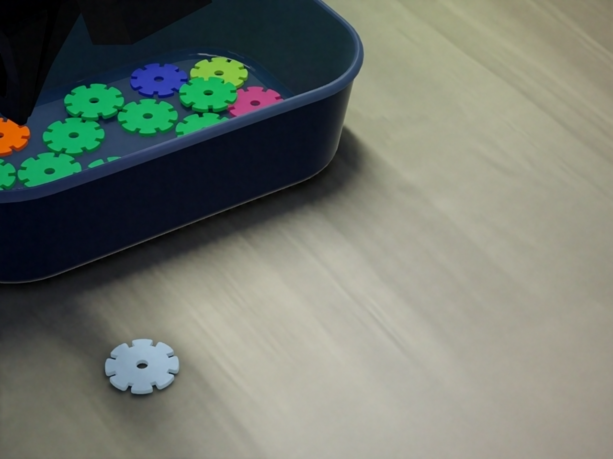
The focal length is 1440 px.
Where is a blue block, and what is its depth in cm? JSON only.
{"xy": [167, 74], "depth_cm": 82.6}
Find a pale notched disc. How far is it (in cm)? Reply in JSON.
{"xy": [129, 369], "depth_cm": 64.5}
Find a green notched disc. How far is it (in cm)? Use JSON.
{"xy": [192, 92], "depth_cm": 80.8}
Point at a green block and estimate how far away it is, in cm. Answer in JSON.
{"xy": [71, 145], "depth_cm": 77.0}
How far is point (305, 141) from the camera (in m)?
0.728
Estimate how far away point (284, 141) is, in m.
0.718
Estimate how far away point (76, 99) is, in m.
0.799
